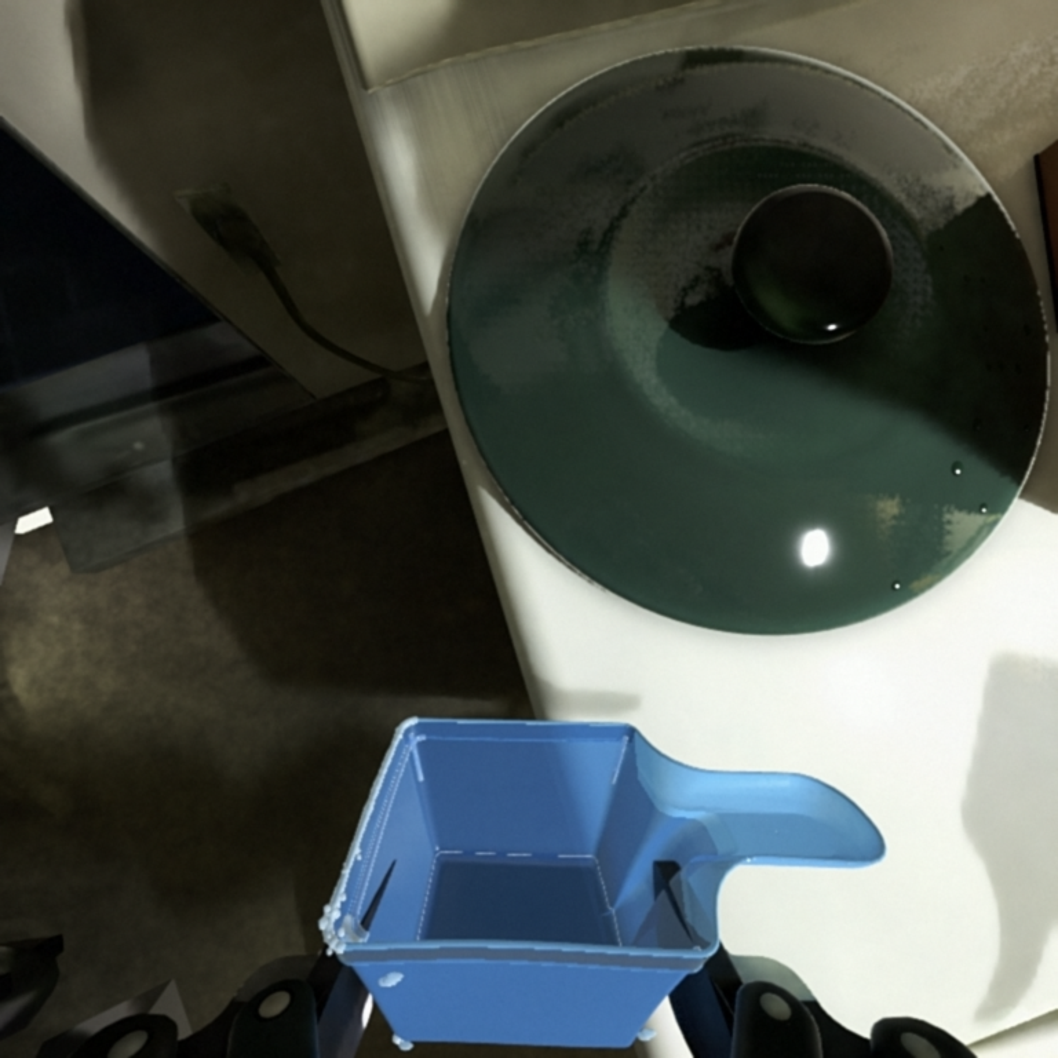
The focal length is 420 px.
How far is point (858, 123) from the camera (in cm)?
16.8
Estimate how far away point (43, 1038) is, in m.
0.95
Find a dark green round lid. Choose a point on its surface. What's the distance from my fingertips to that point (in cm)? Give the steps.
Where the fingertips would meet: at (526, 880), depth ≈ 11.7 cm
Dark green round lid: at (741, 405), depth ≈ 15.5 cm
Forward = object depth - fingertip depth = 15.5 - 11.7 = 3.8 cm
Right of the fingertips ≈ 7.9 cm
Down from the fingertips ≈ -14.5 cm
Straight-line distance = √(forward² + right² + down²) = √(3.8² + 7.9² + (-14.5)²) = 16.9 cm
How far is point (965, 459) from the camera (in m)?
0.16
